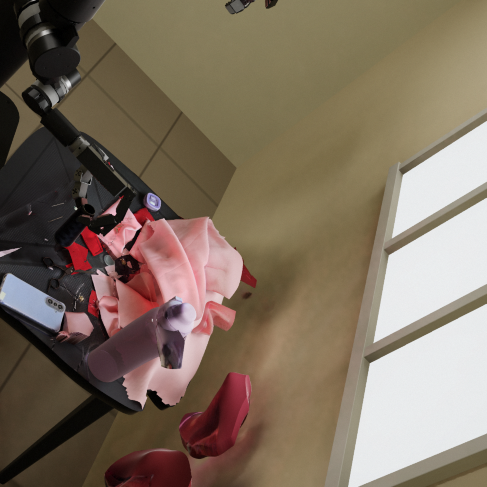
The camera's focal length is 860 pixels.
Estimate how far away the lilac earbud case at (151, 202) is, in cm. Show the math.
True size ≈ 5.6 cm
Edges: (143, 197), (160, 207)
Size in pixels = √((160 − 143)² + (207 − 197)²) = 20 px
Depth = focal length × true size / size in pixels = 860 × 5.6 / 20 = 240.8 cm
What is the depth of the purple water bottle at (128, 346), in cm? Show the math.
True size ≈ 9.7 cm
Edges: (119, 330), (140, 365)
Size in pixels = √((140 − 119)² + (365 − 330)²) = 41 px
Depth = focal length × true size / size in pixels = 860 × 9.7 / 41 = 203.5 cm
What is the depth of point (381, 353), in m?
1.970
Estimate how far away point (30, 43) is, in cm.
172.5
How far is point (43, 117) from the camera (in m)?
2.026
